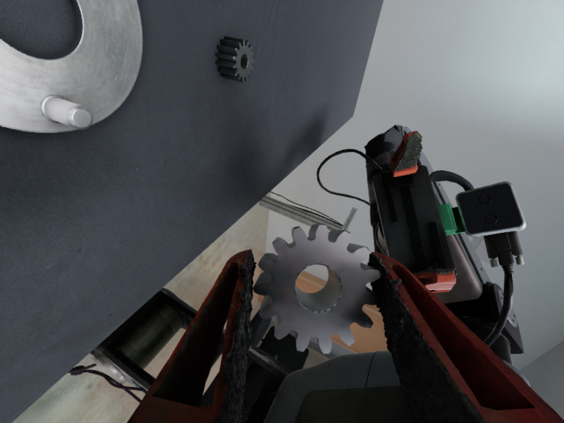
**Question:** Let me know the depth of the planetary gear at (346, 280).
**Answer:** around 3.4 inches

**Question:** which one closer to camera, the spot at (84, 309) or the spot at (57, 84)?
**Answer:** the spot at (57, 84)

**Question:** farther from camera: the spot at (183, 166) or the spot at (476, 209)?
**Answer:** the spot at (183, 166)

**Question:** For the log: distance between the planetary gear at (346, 280) and the spot at (101, 134)?
**Answer:** around 8.7 inches

**Question:** Distance of the spot at (476, 209) relative to the spot at (394, 266)?
**Answer:** around 7.8 inches

**Question:** Is the spot at (101, 134) at less than 4 inches from the camera? Return a boolean.
**Answer:** false

